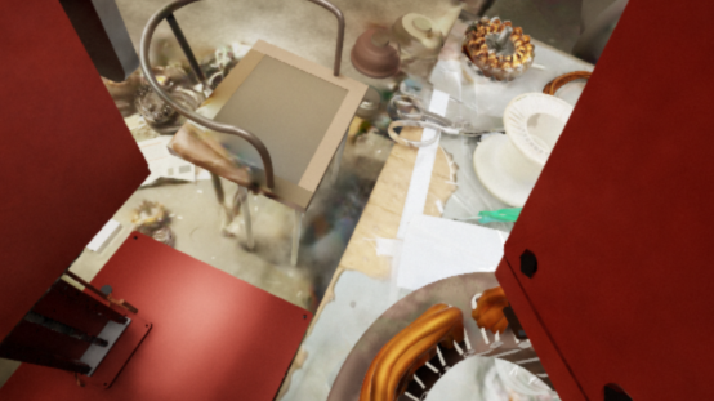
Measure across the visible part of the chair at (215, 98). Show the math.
Real size ≈ 47.5 cm
Edges: (143, 73), (345, 144)
Size in the image = √((345 - 143)² + (144 - 73)²) = 214 px
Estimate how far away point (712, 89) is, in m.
0.04
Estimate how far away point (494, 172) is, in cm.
55.7
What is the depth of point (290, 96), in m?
1.03
